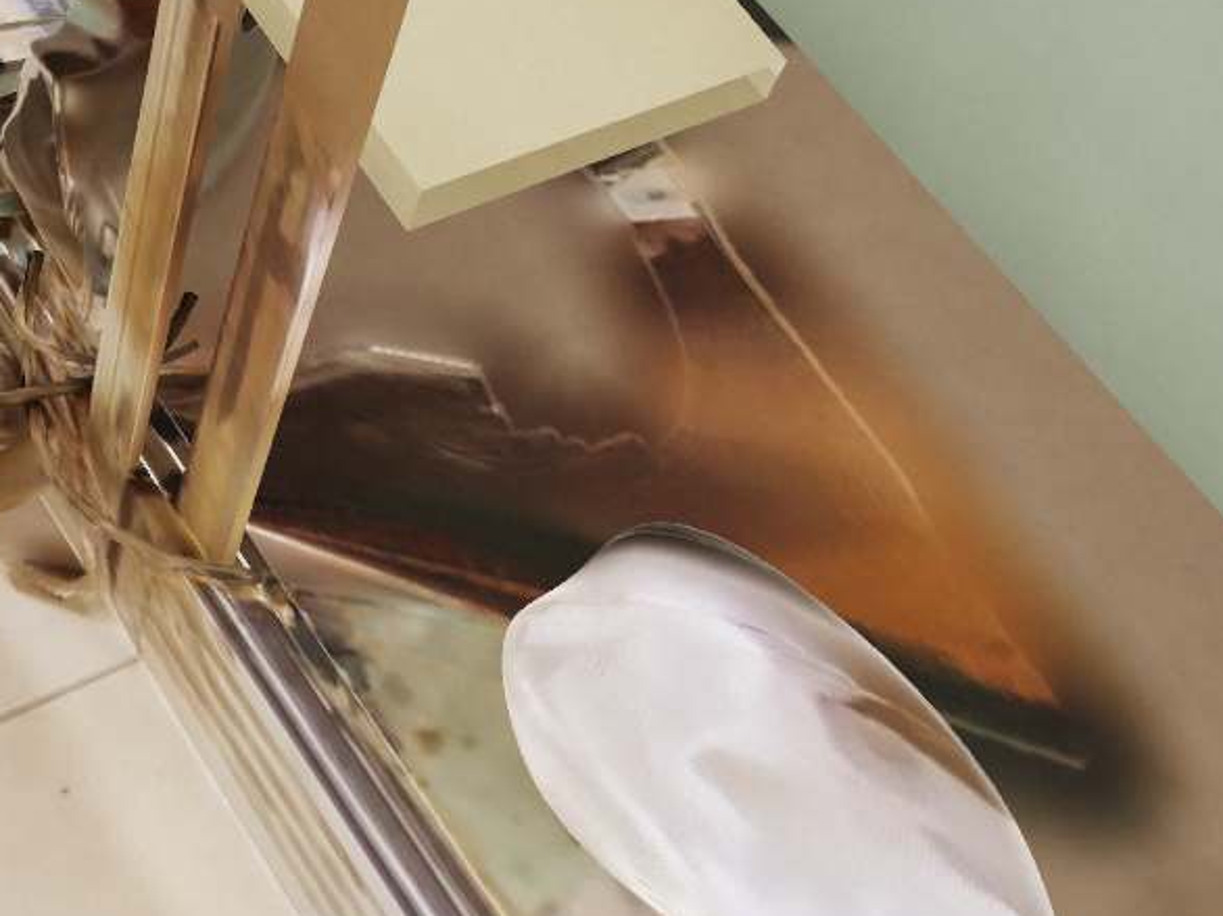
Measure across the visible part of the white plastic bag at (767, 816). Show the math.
Actual span ≈ 13.4 cm
Opposite edges: (660, 913), (911, 686)
Apparent span = sqrt((911 - 660)^2 + (913 - 686)^2) = 338 px
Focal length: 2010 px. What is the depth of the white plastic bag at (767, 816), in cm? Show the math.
Distance from the camera = focal length * actual span / apparent span = 2010 * 13.4 / 338 = 79.7 cm
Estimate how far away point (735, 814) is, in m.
0.761
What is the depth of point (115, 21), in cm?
77.1
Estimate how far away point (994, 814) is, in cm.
78.3
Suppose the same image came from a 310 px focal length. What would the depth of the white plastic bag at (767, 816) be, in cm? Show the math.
Distance from the camera = focal length * actual span / apparent span = 310 * 13.4 / 338 = 12.3 cm
